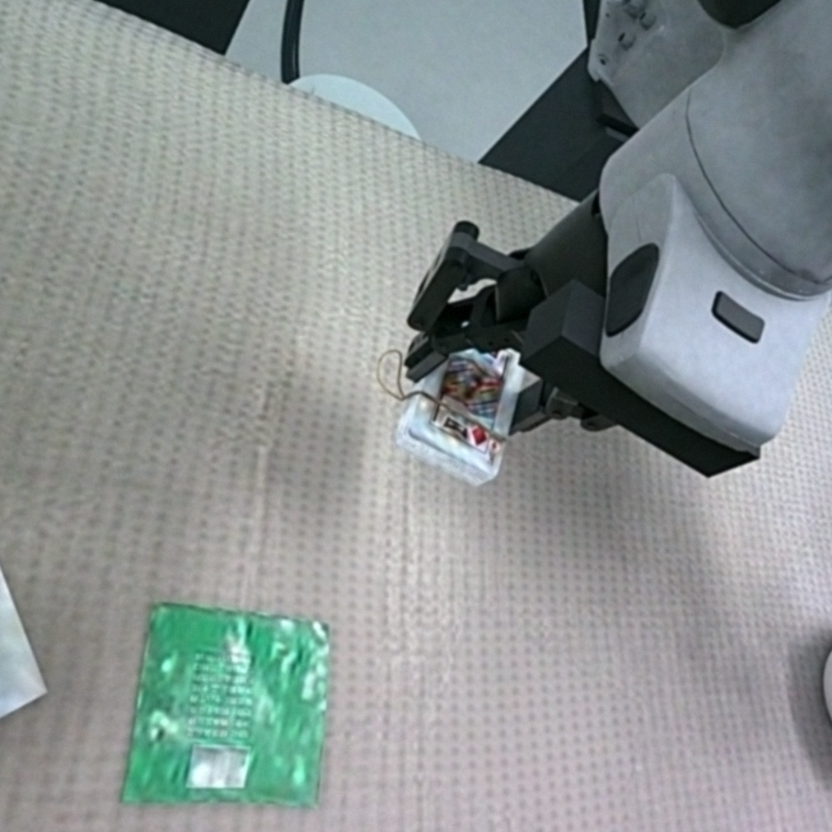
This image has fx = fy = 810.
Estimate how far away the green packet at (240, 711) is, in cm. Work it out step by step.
Real size ≈ 9.7 cm
Edges: (138, 702), (324, 720)
Size in the image = √((324 − 138)² + (720 − 702)²) = 187 px
Distance from the camera = focal length × real size / size in the image = 810 × 9.7 / 187 = 42.0 cm
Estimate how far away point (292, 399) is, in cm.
50.7
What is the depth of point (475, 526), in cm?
53.9
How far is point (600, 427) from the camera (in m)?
0.417
